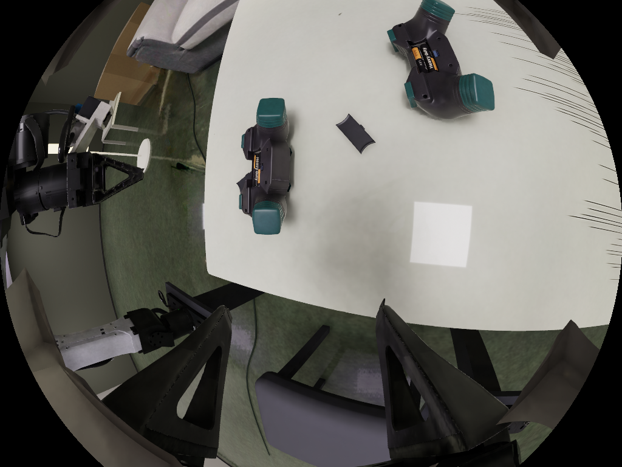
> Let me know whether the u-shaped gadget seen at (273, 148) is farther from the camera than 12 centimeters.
yes
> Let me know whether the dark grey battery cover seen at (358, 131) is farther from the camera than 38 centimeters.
no
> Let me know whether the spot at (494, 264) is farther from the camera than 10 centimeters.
yes
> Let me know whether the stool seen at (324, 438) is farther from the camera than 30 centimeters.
yes
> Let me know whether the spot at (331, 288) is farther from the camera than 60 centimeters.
no
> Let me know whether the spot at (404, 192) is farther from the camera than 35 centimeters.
no
